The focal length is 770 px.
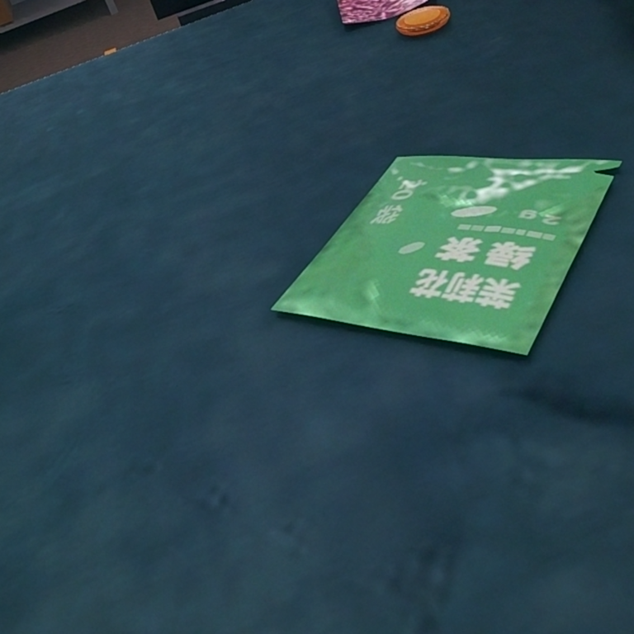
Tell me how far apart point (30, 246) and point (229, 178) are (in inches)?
3.81

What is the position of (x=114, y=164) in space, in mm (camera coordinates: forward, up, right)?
(399, 79, -105)

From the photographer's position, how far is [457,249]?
0.840 ft

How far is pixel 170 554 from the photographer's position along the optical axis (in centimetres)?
20.1

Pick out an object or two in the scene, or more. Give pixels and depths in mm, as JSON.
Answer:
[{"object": "green packet", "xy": [482, 262], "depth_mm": 247}]

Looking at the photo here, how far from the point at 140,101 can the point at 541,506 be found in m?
0.362

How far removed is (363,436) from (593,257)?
0.095 meters

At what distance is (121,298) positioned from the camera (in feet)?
0.987

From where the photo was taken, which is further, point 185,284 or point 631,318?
point 185,284

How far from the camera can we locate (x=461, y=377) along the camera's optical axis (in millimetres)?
220

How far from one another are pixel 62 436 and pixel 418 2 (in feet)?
1.074

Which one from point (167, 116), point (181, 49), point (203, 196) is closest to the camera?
point (203, 196)

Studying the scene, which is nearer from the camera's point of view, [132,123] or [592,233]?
[592,233]

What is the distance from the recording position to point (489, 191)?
0.277 m

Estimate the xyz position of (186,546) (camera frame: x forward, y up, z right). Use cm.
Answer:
(20.2, -6.0, -3.4)

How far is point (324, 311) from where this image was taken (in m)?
0.253

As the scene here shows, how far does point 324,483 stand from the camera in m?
0.205

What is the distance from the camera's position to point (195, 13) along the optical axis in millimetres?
578
